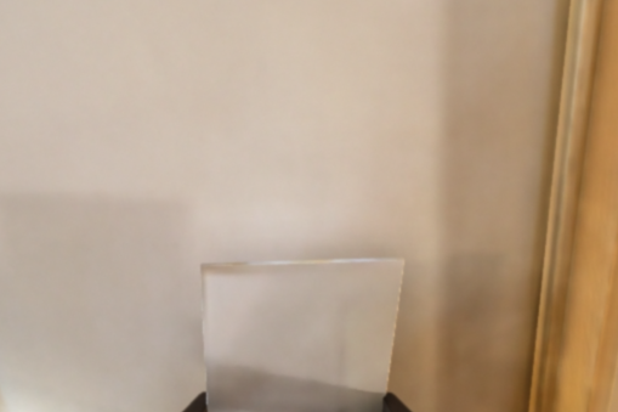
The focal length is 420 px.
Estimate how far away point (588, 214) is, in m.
0.10
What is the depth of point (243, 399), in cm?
9.4
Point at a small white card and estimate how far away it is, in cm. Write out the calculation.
Pixel: (302, 385)
Opposite edges: (206, 382), (387, 382)
Span in pixels = 387 − 206 = 181 px
True span ≈ 4.1 cm
Distance from the camera = focal length × true span / span in pixels = 420 × 4.1 / 181 = 9.5 cm
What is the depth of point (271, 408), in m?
0.10
